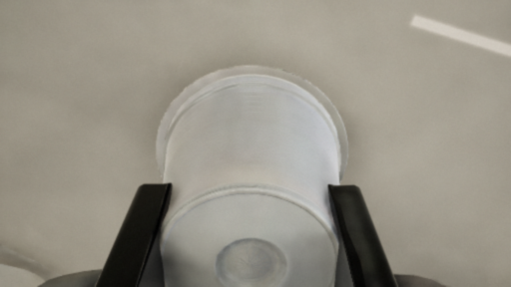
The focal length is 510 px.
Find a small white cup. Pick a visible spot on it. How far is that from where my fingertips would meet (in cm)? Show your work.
Where the fingertips would meet: at (250, 213), depth ≈ 11.6 cm
Small white cup: at (245, 193), depth ≈ 9.2 cm
Ahead = object depth − fingertip depth = 9.2 − 11.6 = -2.4 cm
Right of the fingertips ≈ -0.1 cm
Down from the fingertips ≈ -0.7 cm
Straight-line distance = √(ahead² + right² + down²) = √((-2.4)² + (-0.1)² + (-0.7)²) = 2.5 cm
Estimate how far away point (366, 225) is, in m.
0.096
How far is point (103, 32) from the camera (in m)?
0.148
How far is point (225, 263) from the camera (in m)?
0.101
